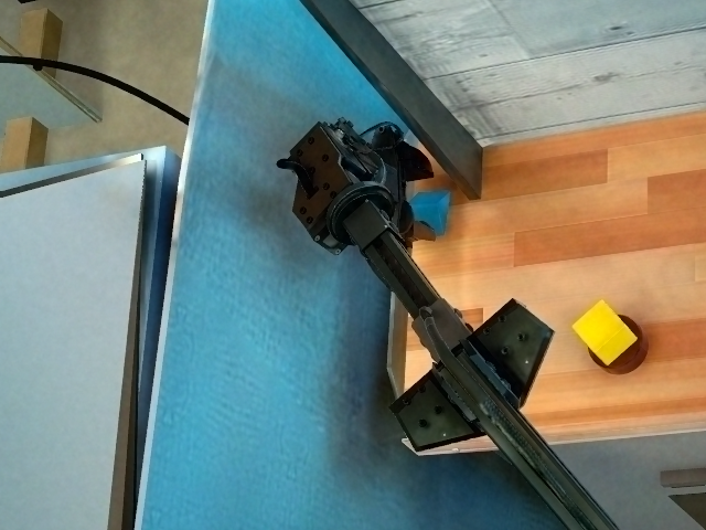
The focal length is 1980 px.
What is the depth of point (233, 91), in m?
1.535
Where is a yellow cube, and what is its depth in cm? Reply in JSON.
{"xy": [592, 325], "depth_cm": 142.2}
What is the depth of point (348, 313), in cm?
160.8
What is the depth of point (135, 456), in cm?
140.6
